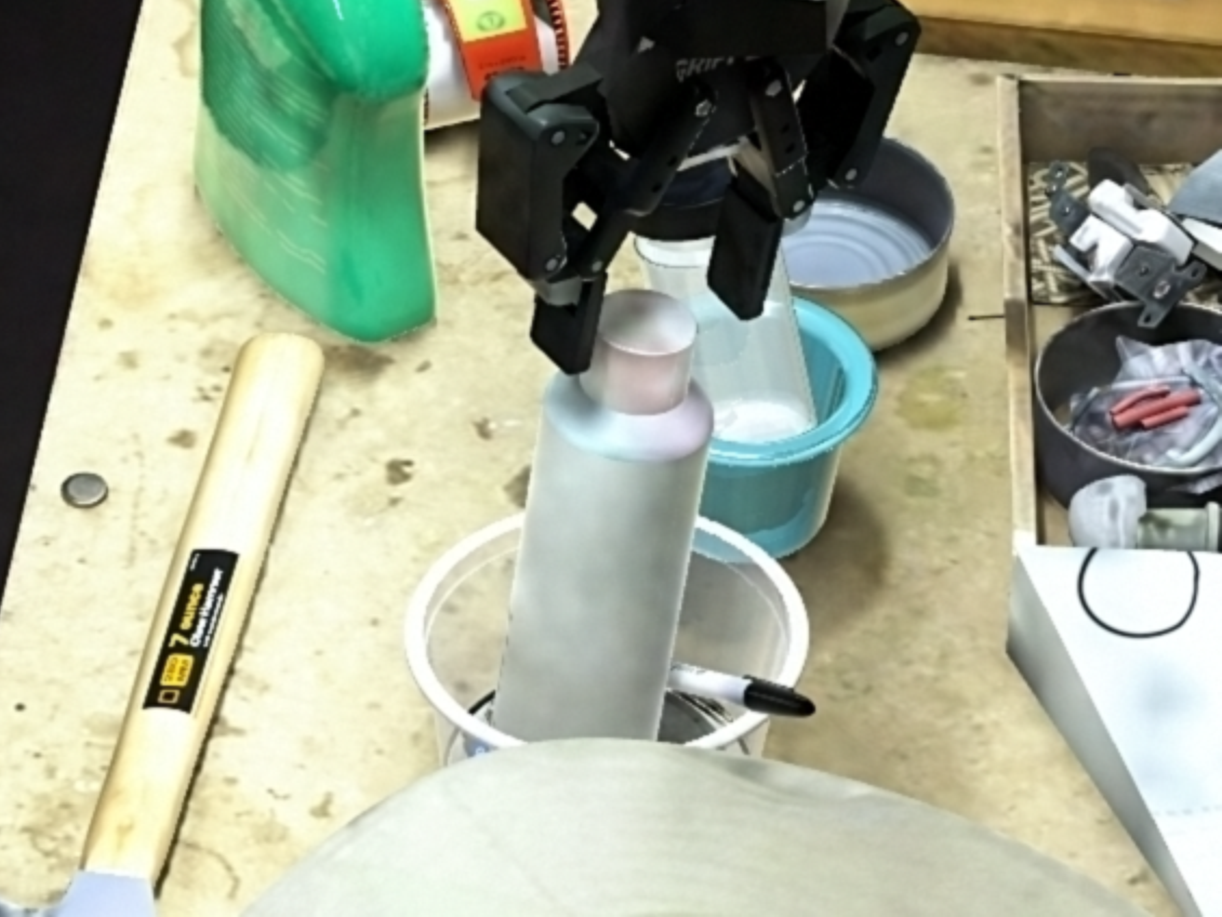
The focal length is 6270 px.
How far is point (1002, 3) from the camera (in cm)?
221.6
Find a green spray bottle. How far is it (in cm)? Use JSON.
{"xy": [327, 78], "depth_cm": 204.4}
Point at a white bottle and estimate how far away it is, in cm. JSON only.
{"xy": [604, 476], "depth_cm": 185.0}
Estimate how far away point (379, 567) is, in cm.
202.9
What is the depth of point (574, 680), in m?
1.897
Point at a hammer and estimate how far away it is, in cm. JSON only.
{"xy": [258, 444], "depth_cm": 204.3}
